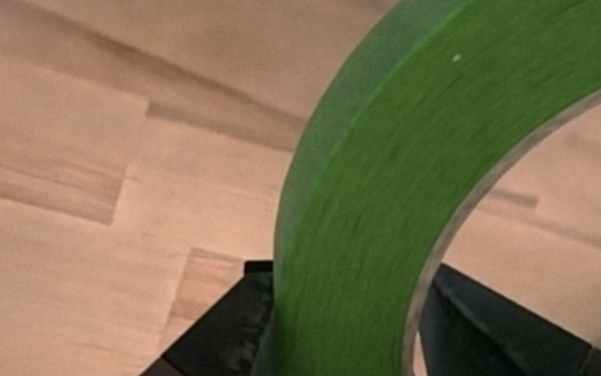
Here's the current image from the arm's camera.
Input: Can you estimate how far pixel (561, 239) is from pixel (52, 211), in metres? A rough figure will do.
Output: 0.20 metres
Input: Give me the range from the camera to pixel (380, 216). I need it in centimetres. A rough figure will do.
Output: 9 centimetres
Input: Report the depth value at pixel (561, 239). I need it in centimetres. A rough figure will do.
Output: 28 centimetres
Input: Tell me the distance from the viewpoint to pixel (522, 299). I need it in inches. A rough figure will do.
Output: 11 inches
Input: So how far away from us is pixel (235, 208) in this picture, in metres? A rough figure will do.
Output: 0.25 metres
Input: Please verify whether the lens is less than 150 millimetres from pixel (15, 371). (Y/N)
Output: N
